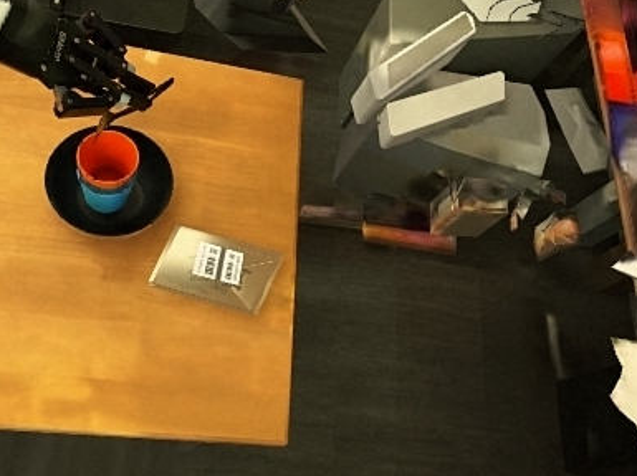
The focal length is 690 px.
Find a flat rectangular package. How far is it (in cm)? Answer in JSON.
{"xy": [191, 253], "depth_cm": 98.3}
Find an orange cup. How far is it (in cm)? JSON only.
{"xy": [101, 171], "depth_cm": 97.0}
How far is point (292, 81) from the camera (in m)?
1.187
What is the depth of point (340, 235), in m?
1.927
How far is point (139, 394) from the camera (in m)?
0.904
